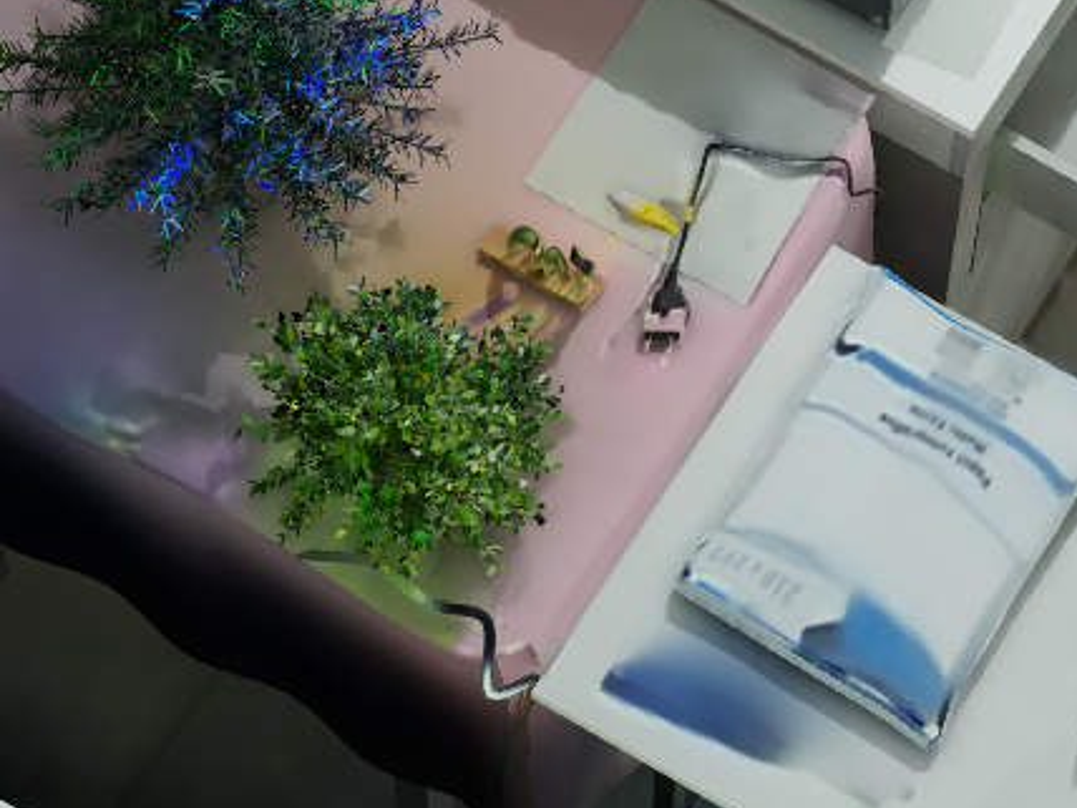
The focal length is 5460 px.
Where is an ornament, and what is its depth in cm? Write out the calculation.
Position in the image: (522, 258)
Edges: (491, 229), (598, 290)
Apparent size = √((598 − 491)² + (290 − 229)²) = 123 px
Physical size ≈ 10.1 cm
Distance from the camera = focal length × physical size ÷ apparent size = 5460 × 10.1 ÷ 123 = 448.3 cm
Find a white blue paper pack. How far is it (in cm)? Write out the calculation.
Position in the image: (914, 539)
Edges: (800, 667), (1004, 344)
Apparent size = √((1004 − 800)² + (667 − 344)²) = 382 px
Physical size ≈ 31.9 cm
Distance from the camera = focal length × physical size ÷ apparent size = 5460 × 31.9 ÷ 382 = 456.0 cm
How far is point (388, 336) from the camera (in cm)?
430.3
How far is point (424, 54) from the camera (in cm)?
445.3
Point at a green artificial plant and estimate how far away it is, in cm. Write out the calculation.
Position in the image: (398, 391)
Edges: (364, 553), (435, 289)
Apparent size = √((435 − 364)² + (553 − 289)²) = 273 px
Physical size ≈ 21.6 cm
Distance from the camera = focal length × physical size ÷ apparent size = 5460 × 21.6 ÷ 273 = 432.0 cm
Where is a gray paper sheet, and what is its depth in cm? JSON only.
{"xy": [710, 56], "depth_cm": 451.7}
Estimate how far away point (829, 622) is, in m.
4.310
